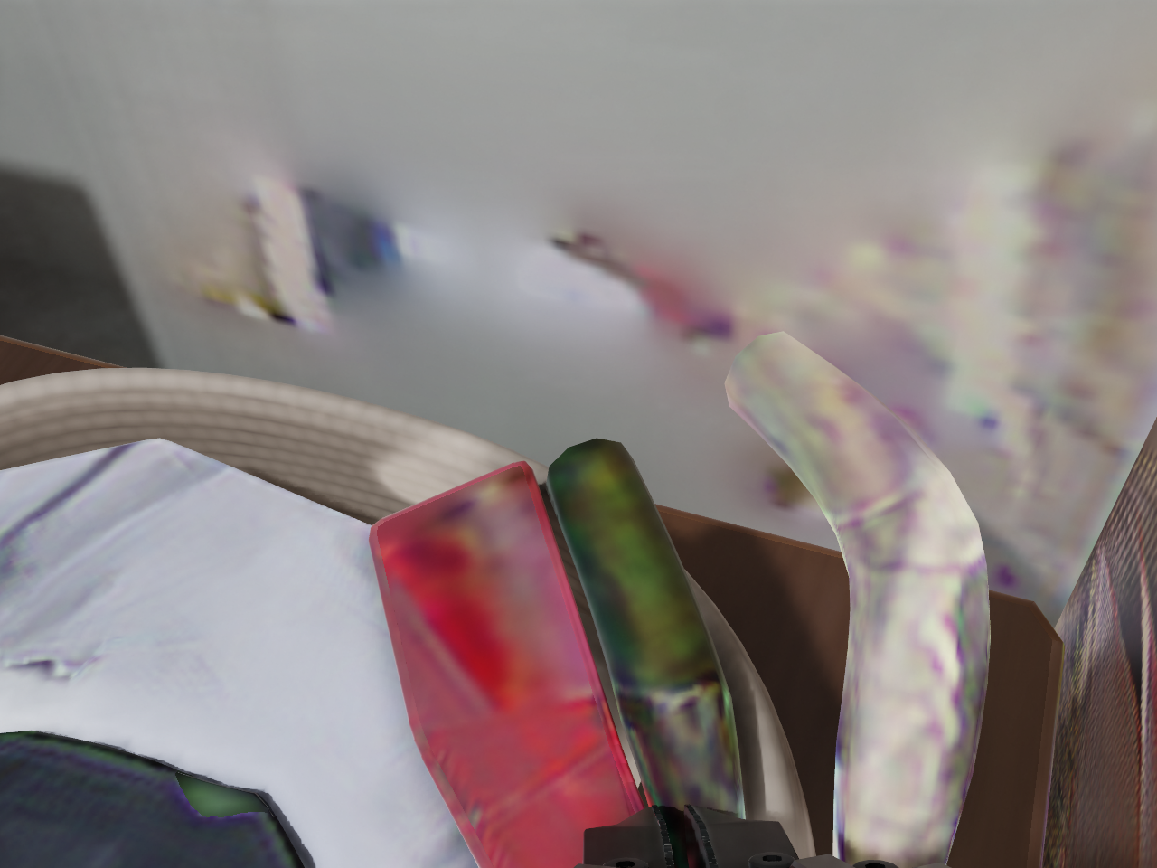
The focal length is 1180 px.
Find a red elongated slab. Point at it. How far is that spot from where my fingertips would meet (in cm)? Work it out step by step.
Where the fingertips would meet: at (669, 819), depth ≈ 22.3 cm
Red elongated slab: at (456, 599), depth ≈ 25.7 cm
Forward = object depth - fingertip depth = 25.7 - 22.3 = 3.4 cm
Right of the fingertips ≈ -4.4 cm
Down from the fingertips ≈ -3.7 cm
Distance = sqrt(forward^2 + right^2 + down^2) = sqrt(3.4^2 + (-4.4)^2 + (-3.7)^2) = 6.7 cm
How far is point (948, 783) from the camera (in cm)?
20.5
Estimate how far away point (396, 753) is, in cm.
24.7
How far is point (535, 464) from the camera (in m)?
0.307
